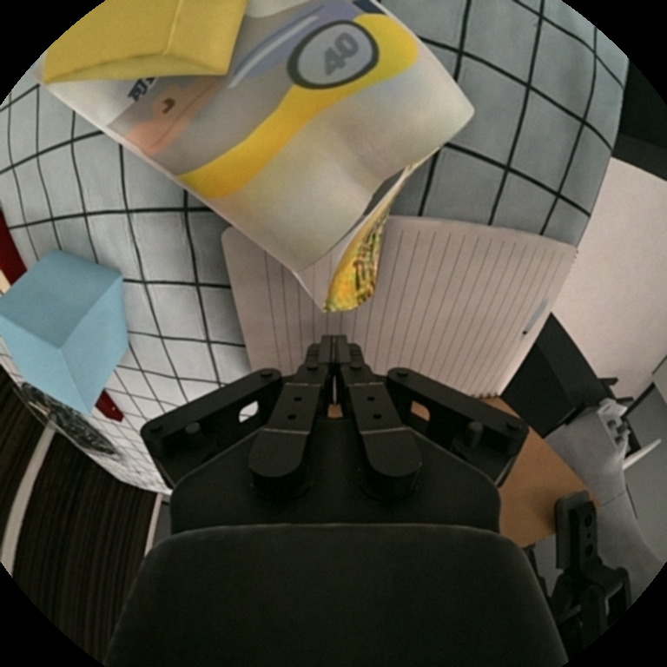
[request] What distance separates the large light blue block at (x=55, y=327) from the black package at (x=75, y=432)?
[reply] 34.1 centimeters.
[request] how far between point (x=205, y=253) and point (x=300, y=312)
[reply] 6.3 centimeters.
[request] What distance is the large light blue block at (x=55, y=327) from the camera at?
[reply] 9.1 centimeters.
